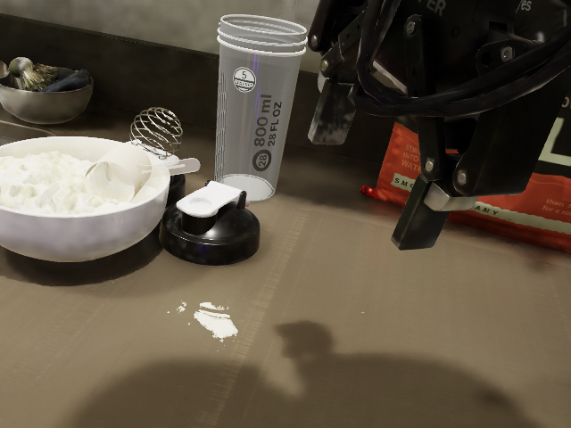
Order the white bowl at (23, 229) and the black shaker lid at (187, 229) by distance to the camera: which is closest?
white bowl

Depth to the translucent scoop at (118, 159), please. (in cm)
50.5

So is the clear shaker cup at (264, 112) further from the camera than 26 cm, would you say?
yep

How far does the spot at (382, 338) lie from the point of view of this shot in cm?
46.7

whats closer to the camera the spot at (83, 107) or the spot at (348, 357)
spot at (348, 357)

